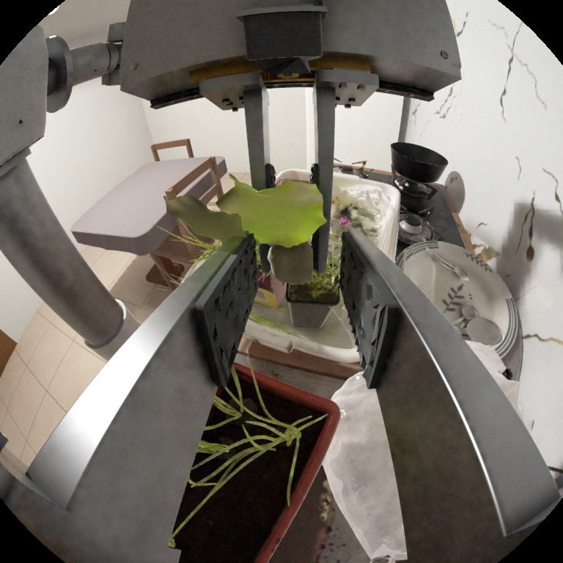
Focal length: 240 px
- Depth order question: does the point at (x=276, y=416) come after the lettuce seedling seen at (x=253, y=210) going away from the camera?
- Yes
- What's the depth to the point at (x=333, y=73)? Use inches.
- 2.9 inches
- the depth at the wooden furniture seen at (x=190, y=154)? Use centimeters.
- 162.5 centimeters
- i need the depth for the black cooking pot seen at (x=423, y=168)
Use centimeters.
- 56.8 centimeters
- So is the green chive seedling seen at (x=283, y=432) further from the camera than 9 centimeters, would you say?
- Yes
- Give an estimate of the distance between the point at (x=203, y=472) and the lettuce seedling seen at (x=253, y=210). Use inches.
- 10.2 inches
